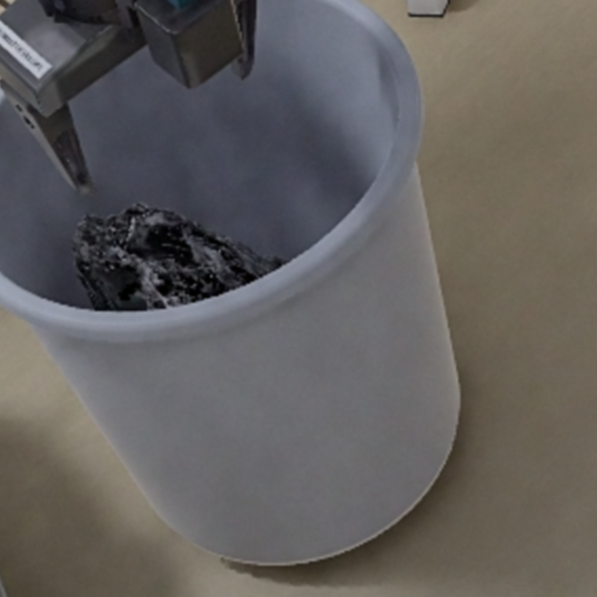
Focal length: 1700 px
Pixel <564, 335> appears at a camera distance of 98 centimeters.
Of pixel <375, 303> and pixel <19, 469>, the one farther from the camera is pixel <19, 469>.
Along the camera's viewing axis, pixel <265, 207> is 97 centimeters out.
